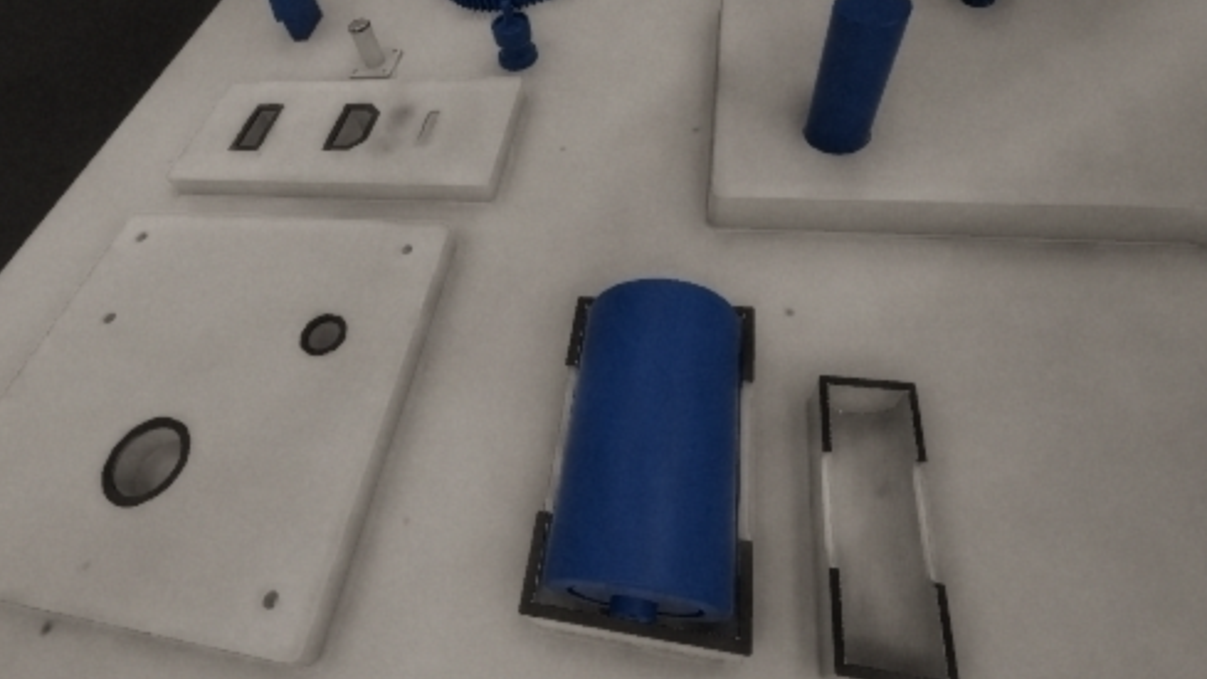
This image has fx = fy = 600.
The real-world width of the thick blue cylinder near (677, 556) is close to three centimetres.
The real-world length of the thick blue cylinder near (677, 556) comes to approximately six centimetres.
In this image, the depth of the small blue cylinder near (517, 30) is roughly twenty-one centimetres.
